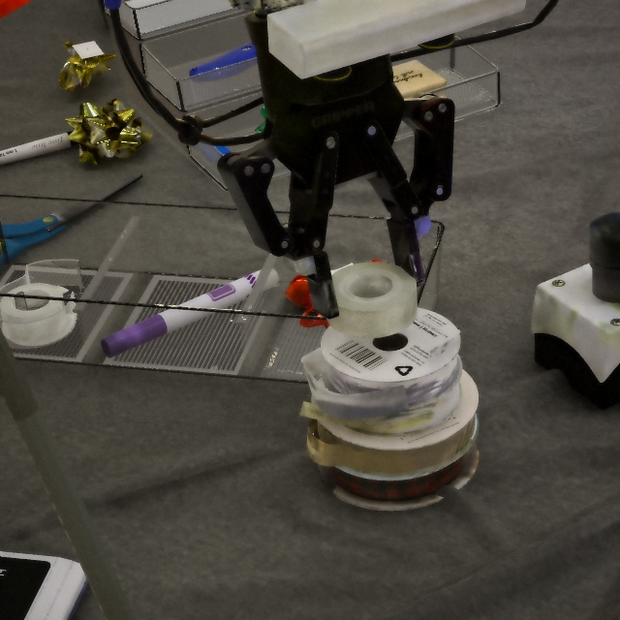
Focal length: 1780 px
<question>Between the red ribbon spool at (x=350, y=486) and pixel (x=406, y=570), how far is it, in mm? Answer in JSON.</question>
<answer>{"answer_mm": 69}</answer>
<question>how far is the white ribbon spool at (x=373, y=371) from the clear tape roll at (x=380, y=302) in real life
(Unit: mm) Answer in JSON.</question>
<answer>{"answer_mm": 40}</answer>
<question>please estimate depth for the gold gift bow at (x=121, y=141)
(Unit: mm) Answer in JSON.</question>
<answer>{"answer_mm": 1426}</answer>
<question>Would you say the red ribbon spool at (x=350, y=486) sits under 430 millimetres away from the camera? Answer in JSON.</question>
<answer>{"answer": false}</answer>
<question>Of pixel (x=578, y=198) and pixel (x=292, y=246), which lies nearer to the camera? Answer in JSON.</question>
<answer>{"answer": "pixel (x=292, y=246)"}</answer>
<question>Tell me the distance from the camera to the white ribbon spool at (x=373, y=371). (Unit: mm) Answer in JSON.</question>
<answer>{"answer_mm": 1015}</answer>
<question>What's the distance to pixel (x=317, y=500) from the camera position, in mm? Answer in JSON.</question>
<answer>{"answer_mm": 1056}</answer>
